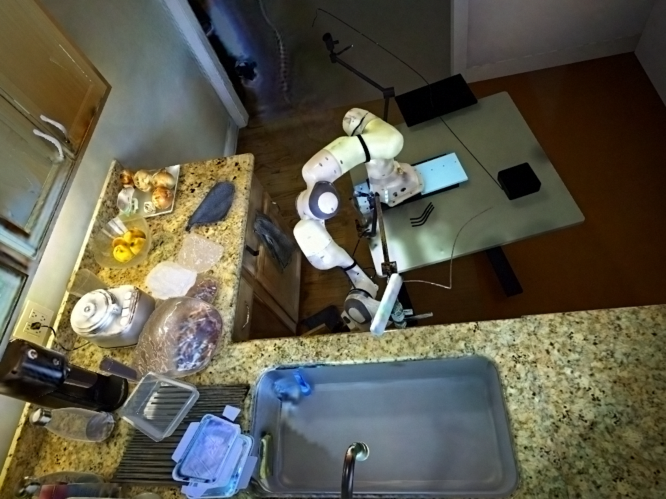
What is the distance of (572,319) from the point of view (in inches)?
48.23

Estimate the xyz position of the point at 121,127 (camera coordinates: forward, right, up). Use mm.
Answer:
(2055, -1041, 603)

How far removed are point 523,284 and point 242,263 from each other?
1.492 metres

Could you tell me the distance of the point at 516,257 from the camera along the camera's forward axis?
2.320 meters

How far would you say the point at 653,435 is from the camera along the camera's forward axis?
1045 millimetres

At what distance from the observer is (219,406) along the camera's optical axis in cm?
134.6

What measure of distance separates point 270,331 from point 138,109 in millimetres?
1378

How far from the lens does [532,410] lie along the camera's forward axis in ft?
3.723

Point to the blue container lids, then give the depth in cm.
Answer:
[213, 447], 124.8 cm

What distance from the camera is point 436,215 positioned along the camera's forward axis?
1.709 metres

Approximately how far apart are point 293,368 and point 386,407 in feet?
1.180

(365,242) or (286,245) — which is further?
(365,242)

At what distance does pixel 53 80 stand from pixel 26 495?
1.187m

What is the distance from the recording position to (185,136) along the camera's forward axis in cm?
264.0

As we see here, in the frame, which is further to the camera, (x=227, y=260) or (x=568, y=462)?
(x=227, y=260)

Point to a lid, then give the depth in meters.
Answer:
(215, 490), 1.203 meters

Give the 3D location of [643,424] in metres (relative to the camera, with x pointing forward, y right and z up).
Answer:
(1.061, 0.788, -0.445)

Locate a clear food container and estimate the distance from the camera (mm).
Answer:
(157, 421), 1363 mm

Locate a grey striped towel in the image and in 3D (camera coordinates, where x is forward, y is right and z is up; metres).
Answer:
(282, 254), at (2.001, -0.241, -0.023)

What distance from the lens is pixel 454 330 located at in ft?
4.236

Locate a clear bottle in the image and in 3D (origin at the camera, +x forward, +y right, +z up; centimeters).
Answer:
[84,422], at (128.0, -76.0, -52.9)

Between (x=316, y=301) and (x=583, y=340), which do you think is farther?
(x=316, y=301)
